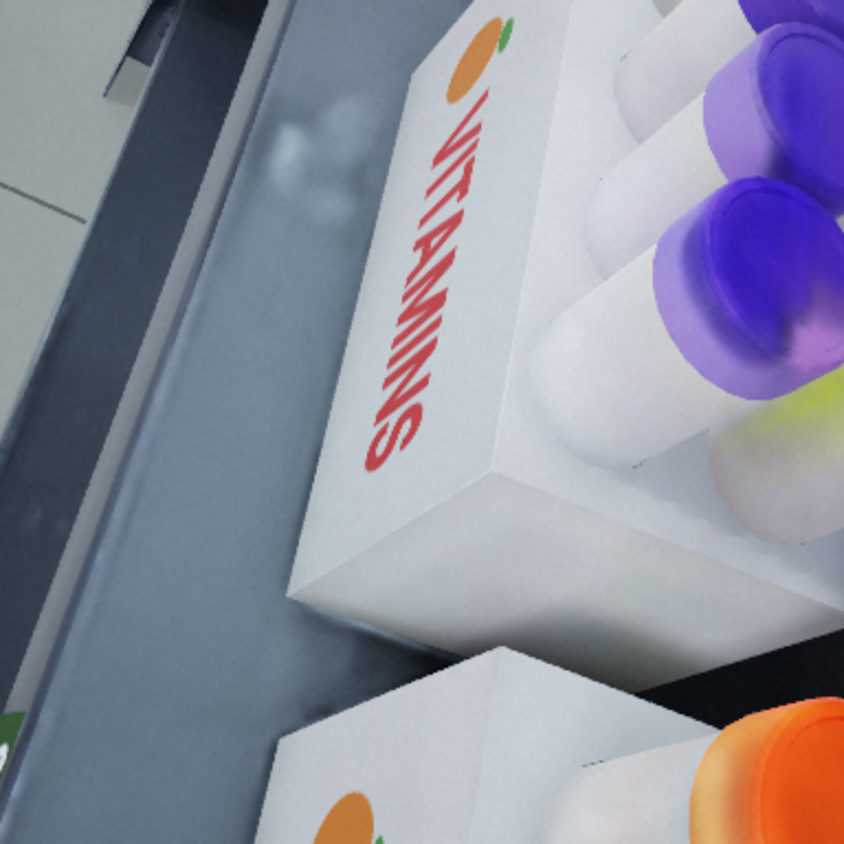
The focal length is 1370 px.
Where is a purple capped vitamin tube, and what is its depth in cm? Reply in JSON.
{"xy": [776, 321], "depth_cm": 20.2}
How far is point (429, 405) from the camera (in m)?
0.266
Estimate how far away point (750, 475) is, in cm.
24.6
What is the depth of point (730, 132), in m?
0.222
